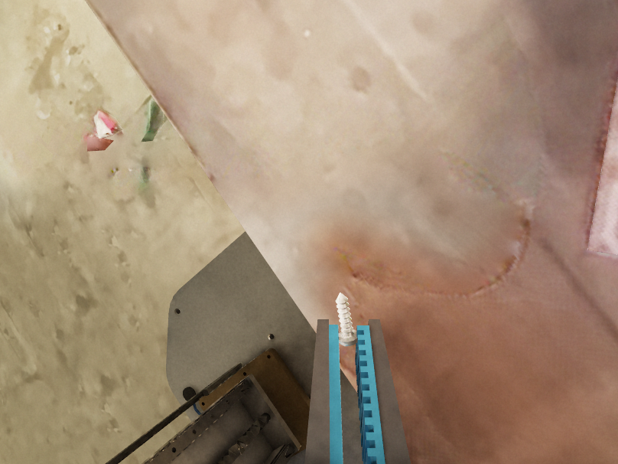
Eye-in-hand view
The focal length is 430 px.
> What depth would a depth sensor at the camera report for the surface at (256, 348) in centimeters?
75.9 centimetres.
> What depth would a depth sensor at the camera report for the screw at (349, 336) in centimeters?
13.6 centimetres.
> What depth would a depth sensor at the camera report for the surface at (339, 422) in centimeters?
10.8 centimetres.
